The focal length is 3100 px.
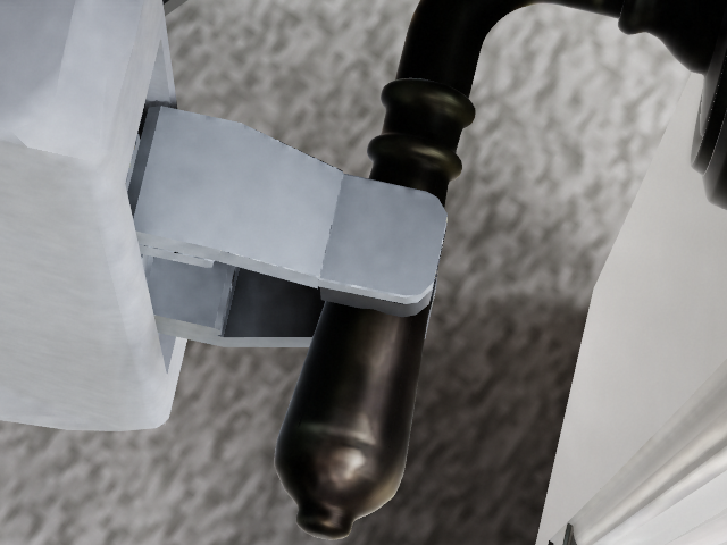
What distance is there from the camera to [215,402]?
4.675 ft

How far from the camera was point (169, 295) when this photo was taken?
0.538 metres

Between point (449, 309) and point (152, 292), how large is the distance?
2.937 ft

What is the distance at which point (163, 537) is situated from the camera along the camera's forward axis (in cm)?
141.7

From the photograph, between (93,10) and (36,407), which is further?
(36,407)

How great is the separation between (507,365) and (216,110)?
0.588 feet

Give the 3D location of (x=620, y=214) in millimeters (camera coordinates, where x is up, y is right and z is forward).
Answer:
(27, 119, 1434)

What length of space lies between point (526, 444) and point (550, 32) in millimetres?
193

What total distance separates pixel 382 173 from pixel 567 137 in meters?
0.927

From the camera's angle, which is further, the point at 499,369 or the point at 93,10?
the point at 499,369

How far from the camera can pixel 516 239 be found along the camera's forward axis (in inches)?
56.43

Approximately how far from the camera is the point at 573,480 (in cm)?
109.3

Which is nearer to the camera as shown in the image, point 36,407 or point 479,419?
point 36,407

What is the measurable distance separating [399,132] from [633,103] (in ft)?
3.056

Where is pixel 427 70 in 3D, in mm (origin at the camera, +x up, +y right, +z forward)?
(34, 11, 521)

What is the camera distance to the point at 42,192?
44.1 centimetres

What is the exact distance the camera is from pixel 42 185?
437mm

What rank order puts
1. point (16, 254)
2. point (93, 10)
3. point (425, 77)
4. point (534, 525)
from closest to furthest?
1. point (93, 10)
2. point (16, 254)
3. point (425, 77)
4. point (534, 525)

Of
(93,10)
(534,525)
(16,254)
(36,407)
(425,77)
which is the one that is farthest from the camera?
(534,525)

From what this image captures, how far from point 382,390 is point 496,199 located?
93.6 cm

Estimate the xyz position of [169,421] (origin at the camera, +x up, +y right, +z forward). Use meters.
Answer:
(-0.069, -0.089, 1.424)

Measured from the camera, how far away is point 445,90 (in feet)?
1.703

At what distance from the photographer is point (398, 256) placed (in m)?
0.494
